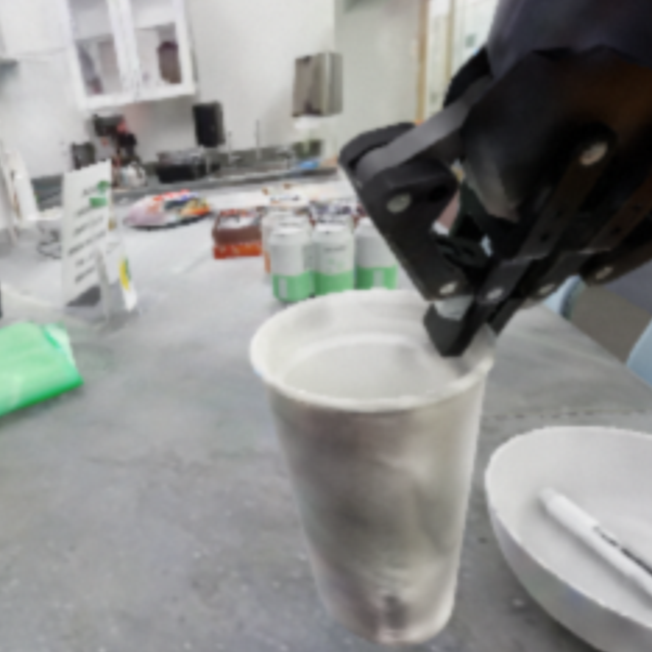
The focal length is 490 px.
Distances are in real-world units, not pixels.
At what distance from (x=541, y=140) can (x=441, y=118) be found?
0.94 inches

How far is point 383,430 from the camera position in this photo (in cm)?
17.8

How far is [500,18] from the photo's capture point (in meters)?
0.13

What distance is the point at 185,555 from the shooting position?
0.39m

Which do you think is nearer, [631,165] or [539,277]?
[631,165]

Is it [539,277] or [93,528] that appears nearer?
[539,277]

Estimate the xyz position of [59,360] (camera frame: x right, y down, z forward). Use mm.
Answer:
(-373, 49, 609)

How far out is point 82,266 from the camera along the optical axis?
896 mm

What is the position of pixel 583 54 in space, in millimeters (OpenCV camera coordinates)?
(50, -58, 123)

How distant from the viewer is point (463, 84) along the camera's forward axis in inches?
5.46

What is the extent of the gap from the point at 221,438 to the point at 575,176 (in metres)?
0.45

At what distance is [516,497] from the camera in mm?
440

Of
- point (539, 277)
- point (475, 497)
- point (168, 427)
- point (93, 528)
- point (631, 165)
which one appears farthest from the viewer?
point (168, 427)

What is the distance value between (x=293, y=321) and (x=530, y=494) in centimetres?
29.5

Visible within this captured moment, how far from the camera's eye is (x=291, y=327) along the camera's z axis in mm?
238

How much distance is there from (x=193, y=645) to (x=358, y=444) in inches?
9.83

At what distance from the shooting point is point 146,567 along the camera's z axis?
0.38m
